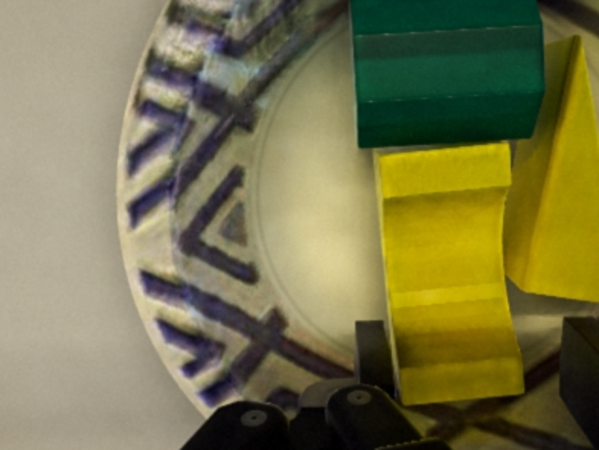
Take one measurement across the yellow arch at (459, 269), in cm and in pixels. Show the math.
Real span ≈ 2.9 cm
Edge pixels: (384, 277), (502, 266)
Apparent span = √((502 − 384)² + (277 − 266)²) = 119 px
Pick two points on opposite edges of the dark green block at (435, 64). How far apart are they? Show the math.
Real span ≈ 4.0 cm
Edge pixels: (350, 69), (544, 58)
Apparent span = √((544 − 350)² + (69 − 58)²) = 194 px
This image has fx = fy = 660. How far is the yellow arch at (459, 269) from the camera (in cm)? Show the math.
Depth = focal length × real span / apparent span = 660 × 2.9 / 119 = 16.1 cm
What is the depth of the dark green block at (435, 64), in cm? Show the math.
Depth = focal length × real span / apparent span = 660 × 4.0 / 194 = 13.6 cm
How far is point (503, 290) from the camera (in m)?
0.165
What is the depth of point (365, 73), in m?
0.139
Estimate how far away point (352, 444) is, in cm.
10.5
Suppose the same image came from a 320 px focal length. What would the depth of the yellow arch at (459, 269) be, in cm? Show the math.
Depth = focal length × real span / apparent span = 320 × 2.9 / 119 = 7.8 cm
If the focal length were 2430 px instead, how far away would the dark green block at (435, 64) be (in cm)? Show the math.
Depth = focal length × real span / apparent span = 2430 × 4.0 / 194 = 50.1 cm
